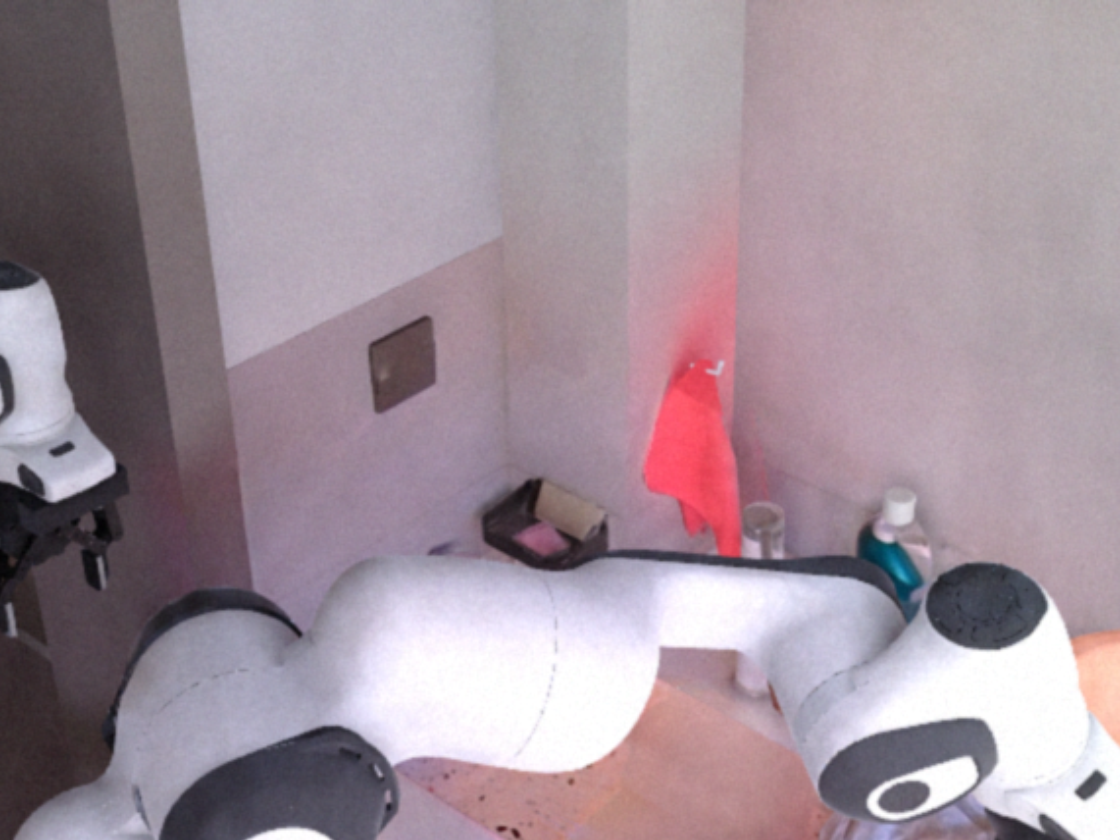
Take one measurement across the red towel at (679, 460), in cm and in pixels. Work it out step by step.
Real size ≈ 10.1 cm
Edges: (645, 463), (735, 457)
Apparent size = √((735 − 645)² + (463 − 457)²) = 90 px
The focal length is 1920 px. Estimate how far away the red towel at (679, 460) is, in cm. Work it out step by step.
Distance from the camera = focal length × real size / apparent size = 1920 × 10.1 / 90 = 215.5 cm
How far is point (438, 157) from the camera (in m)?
2.001
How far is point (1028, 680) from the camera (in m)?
1.130
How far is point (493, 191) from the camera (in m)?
2.087
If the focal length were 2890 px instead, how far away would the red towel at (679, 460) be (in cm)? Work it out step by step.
Distance from the camera = focal length × real size / apparent size = 2890 × 10.1 / 90 = 324.3 cm
